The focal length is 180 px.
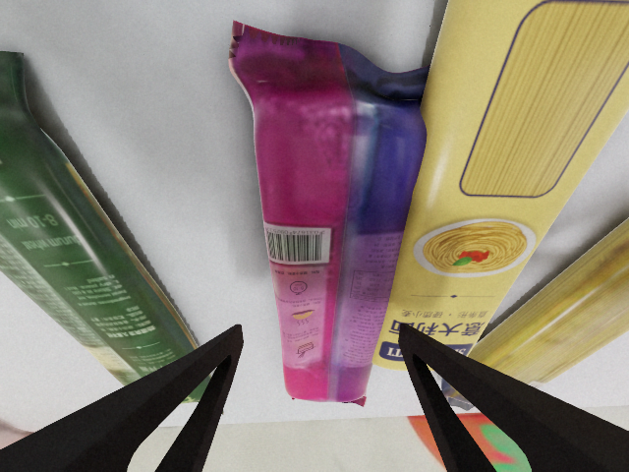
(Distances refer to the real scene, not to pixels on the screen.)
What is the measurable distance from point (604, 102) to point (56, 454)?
19.2 centimetres

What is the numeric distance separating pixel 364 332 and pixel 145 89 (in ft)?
0.66

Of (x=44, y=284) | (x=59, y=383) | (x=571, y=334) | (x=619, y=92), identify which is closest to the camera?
(x=619, y=92)

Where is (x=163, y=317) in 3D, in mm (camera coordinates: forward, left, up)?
(150, 124, -67)

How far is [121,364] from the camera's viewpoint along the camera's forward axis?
6.37 inches

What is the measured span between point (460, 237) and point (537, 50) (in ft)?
0.24

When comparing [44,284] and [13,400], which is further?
[13,400]

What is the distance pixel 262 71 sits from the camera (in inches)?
2.89

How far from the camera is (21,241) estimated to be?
0.341ft

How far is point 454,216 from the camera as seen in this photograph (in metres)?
0.09

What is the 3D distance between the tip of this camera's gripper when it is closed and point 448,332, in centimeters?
10.2

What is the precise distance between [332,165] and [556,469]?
0.10 meters

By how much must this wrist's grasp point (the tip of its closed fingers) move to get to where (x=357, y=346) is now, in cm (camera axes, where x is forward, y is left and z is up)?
(4.6, -3.2, -3.6)

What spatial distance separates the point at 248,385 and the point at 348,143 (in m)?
0.29

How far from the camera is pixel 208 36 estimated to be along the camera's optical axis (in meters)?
0.08

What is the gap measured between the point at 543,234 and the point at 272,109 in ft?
0.51

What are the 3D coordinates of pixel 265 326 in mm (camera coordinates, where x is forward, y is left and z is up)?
(176, 47, -88)

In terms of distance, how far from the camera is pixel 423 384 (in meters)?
0.08

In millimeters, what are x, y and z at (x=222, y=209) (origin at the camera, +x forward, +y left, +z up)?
(122, 62, 17)

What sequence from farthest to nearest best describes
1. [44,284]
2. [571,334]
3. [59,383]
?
[59,383] > [571,334] > [44,284]

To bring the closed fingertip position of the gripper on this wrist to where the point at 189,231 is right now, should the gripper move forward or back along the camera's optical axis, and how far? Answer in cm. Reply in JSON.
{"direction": "forward", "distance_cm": 2.5}

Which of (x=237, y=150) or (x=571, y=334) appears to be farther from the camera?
(x=571, y=334)

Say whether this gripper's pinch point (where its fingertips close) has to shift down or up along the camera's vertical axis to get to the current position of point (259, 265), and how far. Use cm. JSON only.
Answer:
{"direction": "up", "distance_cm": 3.3}

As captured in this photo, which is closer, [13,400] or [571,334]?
[571,334]

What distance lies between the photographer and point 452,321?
129 millimetres

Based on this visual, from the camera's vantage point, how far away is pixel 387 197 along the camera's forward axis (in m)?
0.09

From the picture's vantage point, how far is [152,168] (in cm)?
11.0
